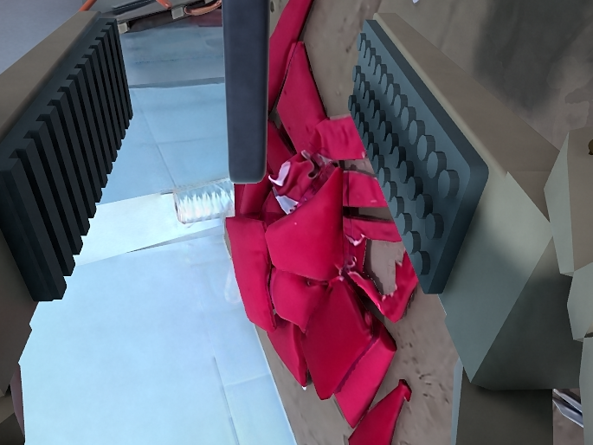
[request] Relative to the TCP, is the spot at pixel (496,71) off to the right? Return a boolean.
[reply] True
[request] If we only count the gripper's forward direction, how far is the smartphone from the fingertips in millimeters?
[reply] 36
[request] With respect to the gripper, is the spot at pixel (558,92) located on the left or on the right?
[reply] right
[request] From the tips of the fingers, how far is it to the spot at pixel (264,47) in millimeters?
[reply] 38
